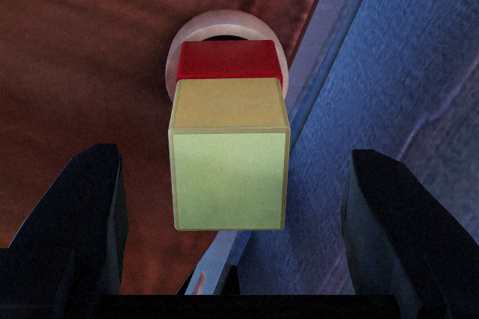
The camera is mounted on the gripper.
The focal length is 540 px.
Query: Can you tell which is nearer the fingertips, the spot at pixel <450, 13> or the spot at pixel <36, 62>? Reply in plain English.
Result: Comparing the spot at pixel <450, 13> with the spot at pixel <36, 62>, the fingertips are nearer to the spot at pixel <36, 62>.
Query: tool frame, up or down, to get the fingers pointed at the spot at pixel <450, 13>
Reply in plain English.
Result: For pointing at the spot at pixel <450, 13>, the required vertical shift in the tool frame is down.
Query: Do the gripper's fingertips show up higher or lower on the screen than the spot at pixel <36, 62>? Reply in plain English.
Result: In the image, the gripper's fingertips appear lower than the spot at pixel <36, 62>.
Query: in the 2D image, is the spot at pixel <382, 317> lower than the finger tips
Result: Yes.
